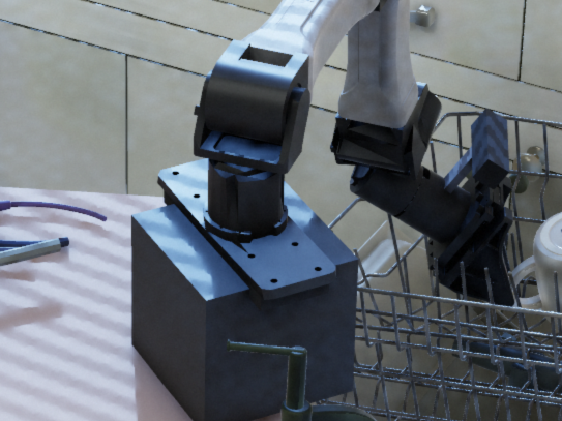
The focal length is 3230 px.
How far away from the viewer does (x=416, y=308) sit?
335.9 cm

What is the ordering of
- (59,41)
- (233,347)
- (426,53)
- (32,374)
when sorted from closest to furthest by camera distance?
(233,347) < (32,374) < (426,53) < (59,41)

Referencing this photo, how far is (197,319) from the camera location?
2.622 m

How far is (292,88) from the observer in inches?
102.34

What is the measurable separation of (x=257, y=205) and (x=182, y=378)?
0.550 feet

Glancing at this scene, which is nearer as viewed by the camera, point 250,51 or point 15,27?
point 250,51

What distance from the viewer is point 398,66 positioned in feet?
9.701

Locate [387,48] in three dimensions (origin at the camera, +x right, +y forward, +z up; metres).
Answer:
(0.097, 2.931, 0.148)

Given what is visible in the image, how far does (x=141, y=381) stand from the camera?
2.728 m

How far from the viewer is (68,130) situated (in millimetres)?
3634

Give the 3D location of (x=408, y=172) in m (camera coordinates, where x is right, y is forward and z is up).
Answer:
(0.120, 3.044, 0.036)

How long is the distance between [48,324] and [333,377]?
262 millimetres

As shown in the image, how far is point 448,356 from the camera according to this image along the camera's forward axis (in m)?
3.355

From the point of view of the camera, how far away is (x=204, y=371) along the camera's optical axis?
8.646 feet

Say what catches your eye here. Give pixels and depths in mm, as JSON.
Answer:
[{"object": "dishwasher rack", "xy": [540, 369], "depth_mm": 3134}]

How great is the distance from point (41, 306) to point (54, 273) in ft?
0.169

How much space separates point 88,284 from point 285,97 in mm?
344

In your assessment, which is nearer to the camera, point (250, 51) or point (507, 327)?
point (250, 51)
